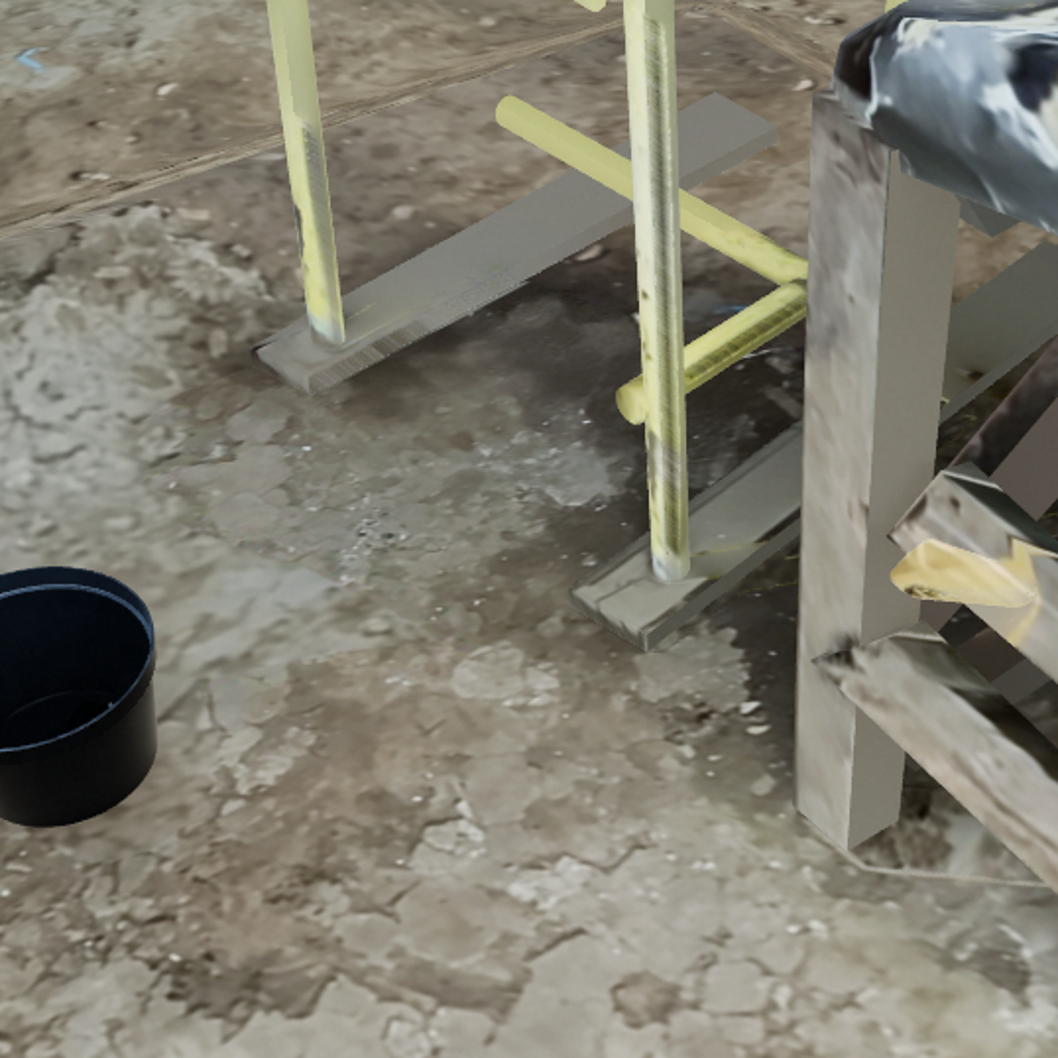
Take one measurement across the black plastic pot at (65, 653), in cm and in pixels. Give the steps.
Physical span ≈ 15.6 cm
Edges: (23, 568), (23, 825)
Apparent span = 825 − 568 = 257 px
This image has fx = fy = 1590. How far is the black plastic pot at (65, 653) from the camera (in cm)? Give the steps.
Distance from the camera = focal length × physical span ÷ apparent span = 1590 × 15.6 ÷ 257 = 96.5 cm
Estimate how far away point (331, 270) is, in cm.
118.4
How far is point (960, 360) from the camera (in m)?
1.231
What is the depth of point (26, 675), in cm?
99.4
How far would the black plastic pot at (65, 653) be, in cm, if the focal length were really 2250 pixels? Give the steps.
Distance from the camera = focal length × physical span ÷ apparent span = 2250 × 15.6 ÷ 257 = 136.6 cm
